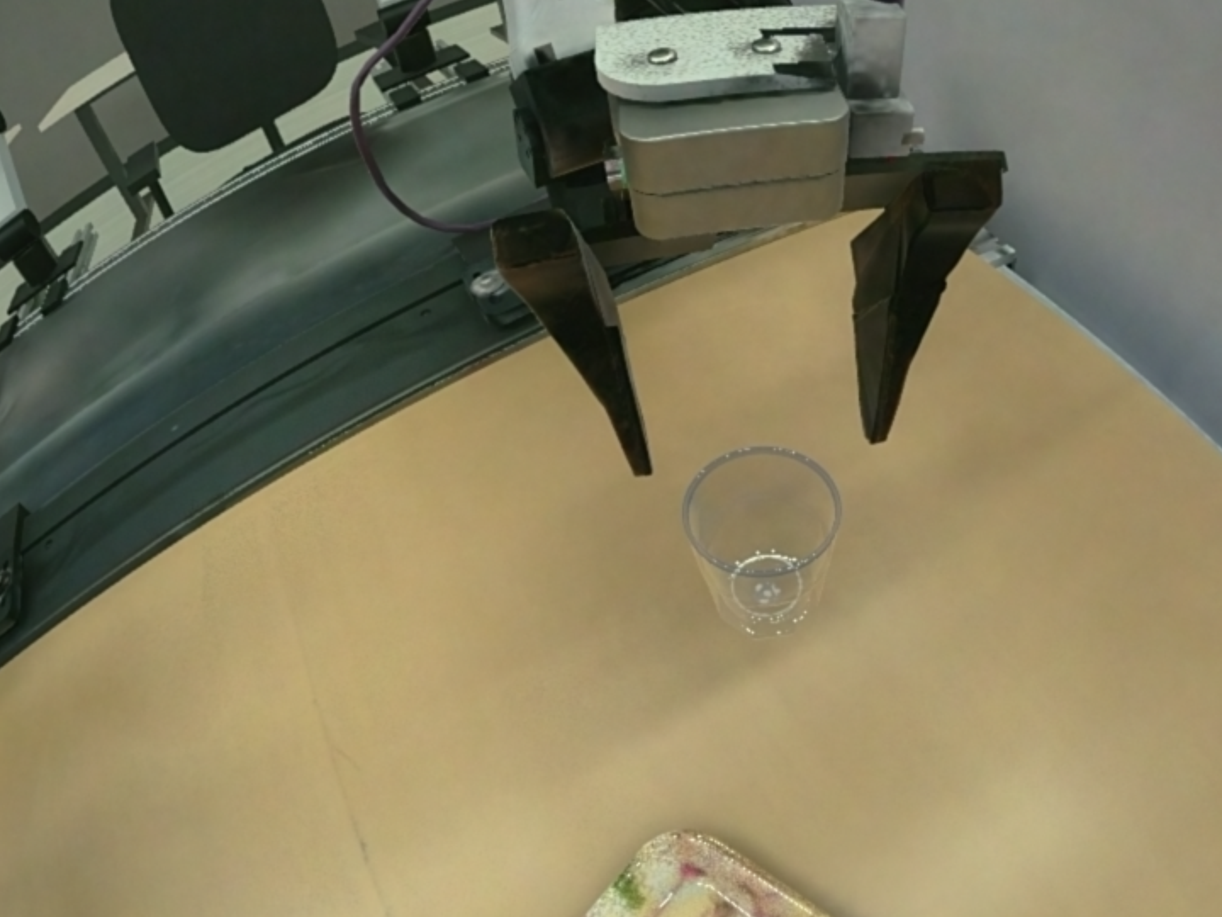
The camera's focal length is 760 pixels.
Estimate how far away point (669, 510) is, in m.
0.40
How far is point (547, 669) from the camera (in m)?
0.35
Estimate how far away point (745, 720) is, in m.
0.33
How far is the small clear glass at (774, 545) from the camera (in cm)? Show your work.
Actual size: about 8.3 cm
Edge pixels: (738, 450), (804, 623)
Size in the image = sqrt((804 - 738)^2 + (623 - 450)^2) = 185 px
Distance = focal length * actual size / size in the image = 760 * 8.3 / 185 = 34.1 cm
